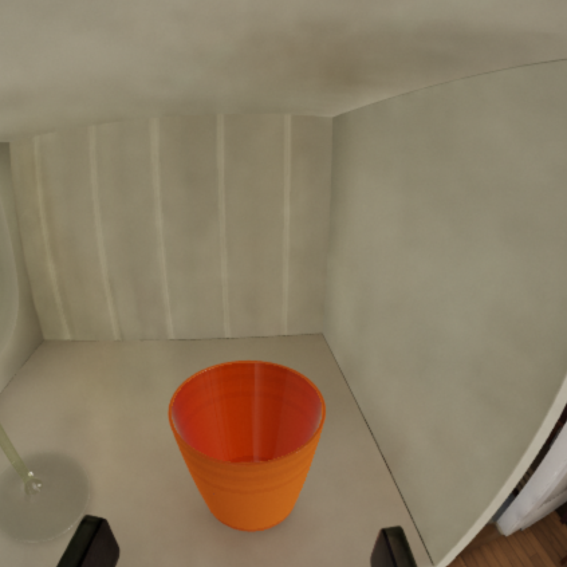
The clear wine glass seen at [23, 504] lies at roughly 13.9 cm from the camera.
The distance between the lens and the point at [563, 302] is 8.2 cm.
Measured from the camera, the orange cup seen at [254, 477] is 12.4 cm away.
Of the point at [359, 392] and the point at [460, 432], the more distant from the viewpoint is the point at [359, 392].
